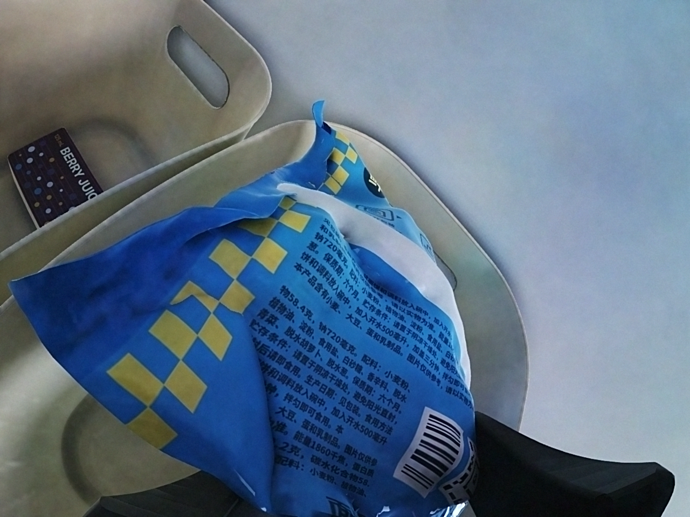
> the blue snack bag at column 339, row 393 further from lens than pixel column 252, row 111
no
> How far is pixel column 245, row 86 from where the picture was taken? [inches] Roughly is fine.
6 inches
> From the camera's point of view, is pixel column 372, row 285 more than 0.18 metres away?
no
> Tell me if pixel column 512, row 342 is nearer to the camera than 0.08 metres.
no
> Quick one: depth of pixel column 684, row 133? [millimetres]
93 millimetres
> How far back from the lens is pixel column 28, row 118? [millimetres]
162 millimetres
